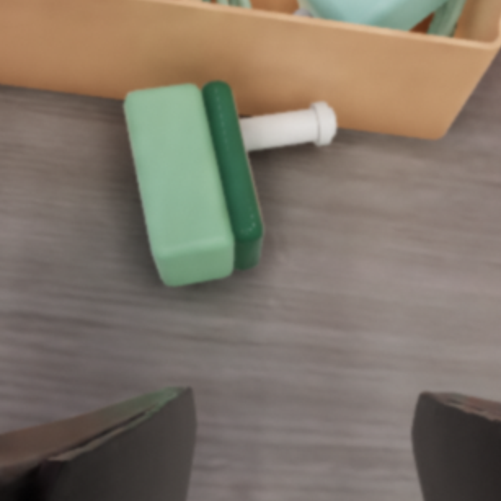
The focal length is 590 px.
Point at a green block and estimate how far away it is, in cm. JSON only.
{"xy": [172, 152], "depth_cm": 15.0}
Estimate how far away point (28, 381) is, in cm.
16.2
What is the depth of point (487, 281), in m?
0.183
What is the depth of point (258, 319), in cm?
17.3
